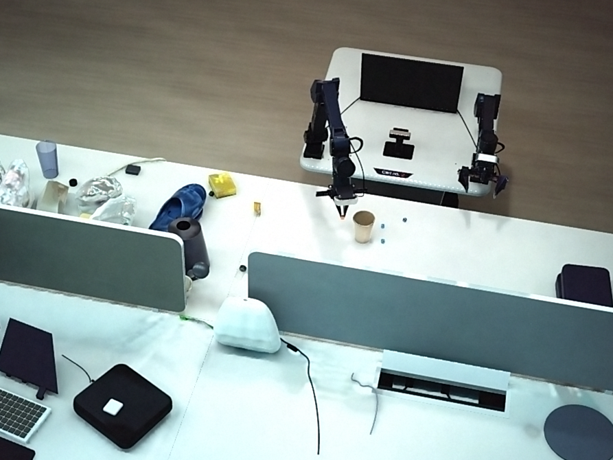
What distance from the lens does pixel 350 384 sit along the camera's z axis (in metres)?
3.12

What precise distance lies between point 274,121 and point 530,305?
2.53 m

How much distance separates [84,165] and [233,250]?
2.291 ft

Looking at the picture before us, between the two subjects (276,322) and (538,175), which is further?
(538,175)

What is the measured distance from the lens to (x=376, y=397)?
307.3 cm

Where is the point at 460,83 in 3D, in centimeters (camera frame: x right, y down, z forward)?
(57.4, -54.7, 393.4)

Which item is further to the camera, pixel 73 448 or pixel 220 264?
pixel 220 264

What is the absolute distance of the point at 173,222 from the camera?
3346mm

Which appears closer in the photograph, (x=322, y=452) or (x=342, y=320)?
(x=322, y=452)

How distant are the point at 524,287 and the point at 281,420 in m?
0.95

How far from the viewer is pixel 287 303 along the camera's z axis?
10.304 feet

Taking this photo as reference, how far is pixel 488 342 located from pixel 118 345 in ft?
3.63

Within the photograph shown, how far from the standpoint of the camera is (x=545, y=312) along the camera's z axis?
294.8 centimetres

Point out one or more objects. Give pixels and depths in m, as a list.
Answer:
- slipper (187, 198): 3.537 m
- black case (129, 391): 3.001 m
- translucent cup (44, 154): 3.646 m
- laptop stand (31, 343): 3.052 m
- black rectangular panel (395, 88): 4.032 m

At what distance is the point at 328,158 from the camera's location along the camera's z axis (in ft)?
12.70

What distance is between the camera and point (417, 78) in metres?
3.96

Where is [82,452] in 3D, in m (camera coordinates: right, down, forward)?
(-0.619, 0.614, 2.918)

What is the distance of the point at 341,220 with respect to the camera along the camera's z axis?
3.63 m
